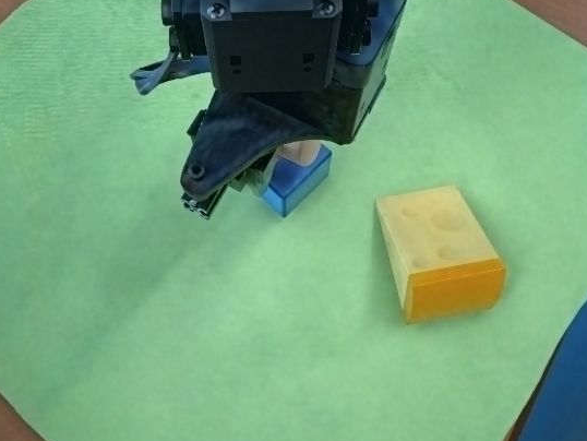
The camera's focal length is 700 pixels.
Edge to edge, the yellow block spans 4.1 cm.
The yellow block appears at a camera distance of 26.4 cm.
